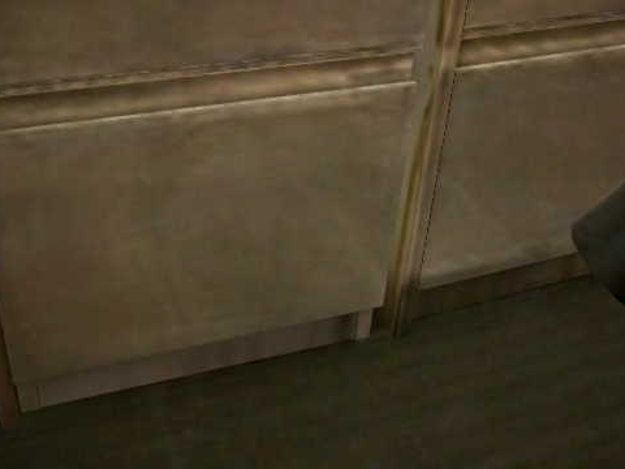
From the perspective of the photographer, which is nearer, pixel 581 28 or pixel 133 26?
pixel 133 26

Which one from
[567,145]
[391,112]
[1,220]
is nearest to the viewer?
[1,220]

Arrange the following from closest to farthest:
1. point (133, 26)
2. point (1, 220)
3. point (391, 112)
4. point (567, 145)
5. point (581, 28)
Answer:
point (133, 26) → point (1, 220) → point (391, 112) → point (581, 28) → point (567, 145)

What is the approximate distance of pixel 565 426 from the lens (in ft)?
2.85

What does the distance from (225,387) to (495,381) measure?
0.29m

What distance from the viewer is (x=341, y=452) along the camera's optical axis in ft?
2.68

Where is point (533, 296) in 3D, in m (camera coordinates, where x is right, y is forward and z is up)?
(0.276, 1.053, -0.077)

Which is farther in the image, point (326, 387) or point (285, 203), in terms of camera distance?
point (326, 387)

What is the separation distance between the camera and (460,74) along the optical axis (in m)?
0.80

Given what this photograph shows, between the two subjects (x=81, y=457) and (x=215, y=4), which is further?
(x=81, y=457)

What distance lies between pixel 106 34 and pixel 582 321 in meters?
0.67

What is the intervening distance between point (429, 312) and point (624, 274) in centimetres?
92.7

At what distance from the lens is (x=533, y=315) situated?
102.0 centimetres

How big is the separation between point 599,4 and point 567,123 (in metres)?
0.13

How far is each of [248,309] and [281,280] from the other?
0.04 metres

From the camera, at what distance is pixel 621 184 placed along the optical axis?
0.301 feet

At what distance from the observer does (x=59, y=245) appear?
711 mm

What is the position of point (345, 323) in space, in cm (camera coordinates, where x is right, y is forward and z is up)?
(3.7, 93.9, -10.0)

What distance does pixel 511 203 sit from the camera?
92.9cm

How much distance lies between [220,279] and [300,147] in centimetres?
15.3

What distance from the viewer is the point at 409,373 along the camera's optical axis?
91.9cm

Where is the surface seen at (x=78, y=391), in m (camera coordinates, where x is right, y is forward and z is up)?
(-0.239, 0.842, -0.161)

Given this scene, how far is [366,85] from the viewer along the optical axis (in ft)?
2.50
